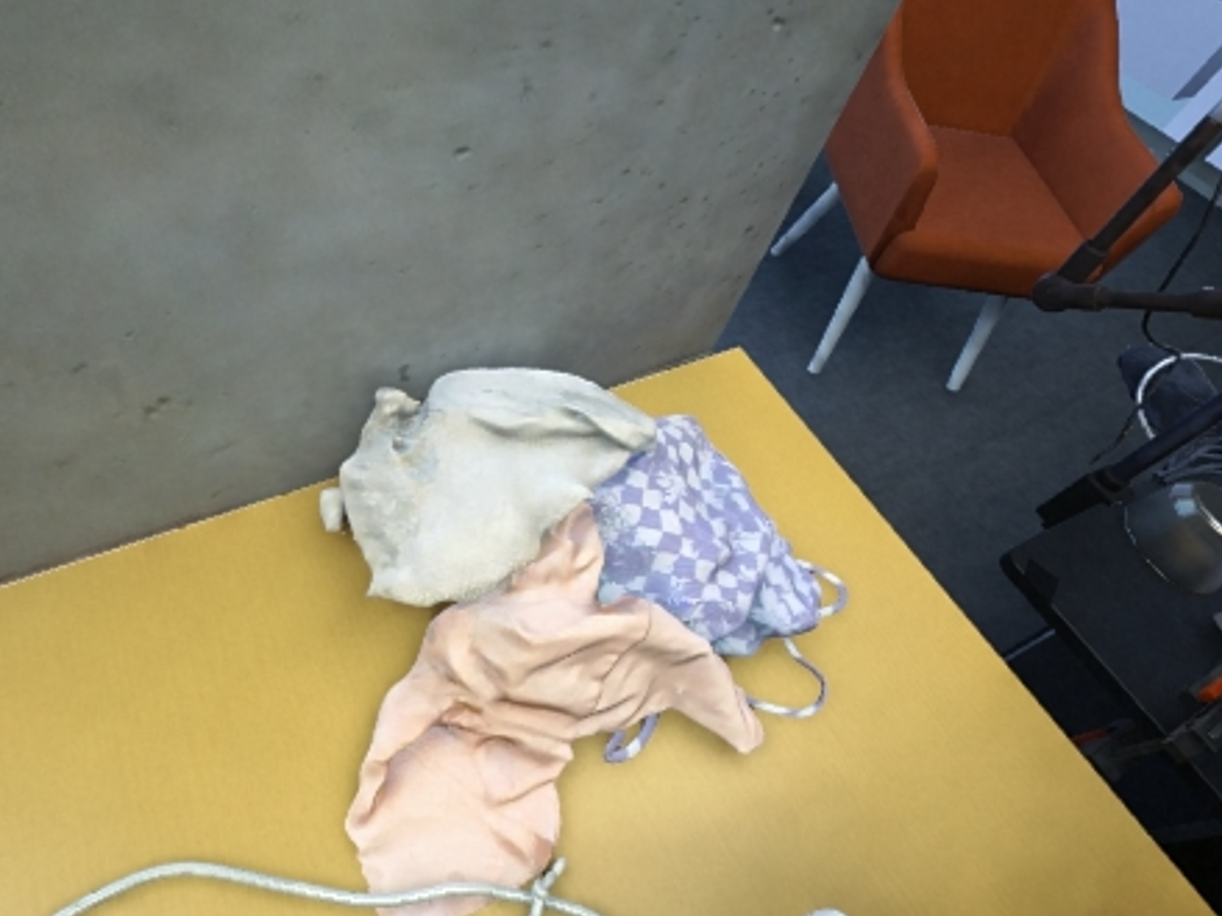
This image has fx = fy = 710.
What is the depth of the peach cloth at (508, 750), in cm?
41.4
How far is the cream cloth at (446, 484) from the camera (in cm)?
49.5
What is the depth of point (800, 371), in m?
1.76
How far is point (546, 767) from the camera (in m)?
0.44
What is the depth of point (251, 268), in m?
0.38
